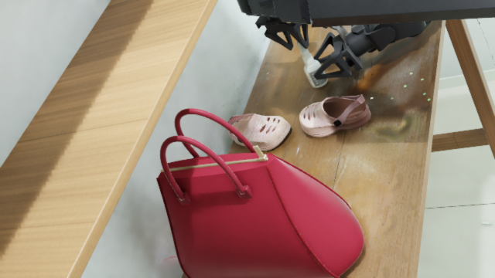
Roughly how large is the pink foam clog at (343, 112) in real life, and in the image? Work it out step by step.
Physical size ≈ 14.6 cm
Edges: (301, 123), (368, 106)
Size in pixels = √((368 − 301)² + (123 − 106)²) = 69 px
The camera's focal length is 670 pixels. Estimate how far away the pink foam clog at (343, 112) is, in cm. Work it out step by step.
Depth = focal length × physical size / size in pixels = 670 × 14.6 / 69 = 141.8 cm
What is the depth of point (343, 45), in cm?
143.0
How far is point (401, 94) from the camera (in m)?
1.381
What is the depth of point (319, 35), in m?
1.680
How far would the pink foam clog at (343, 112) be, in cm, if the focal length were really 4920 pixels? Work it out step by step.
Depth = focal length × physical size / size in pixels = 4920 × 14.6 / 69 = 1041.0 cm
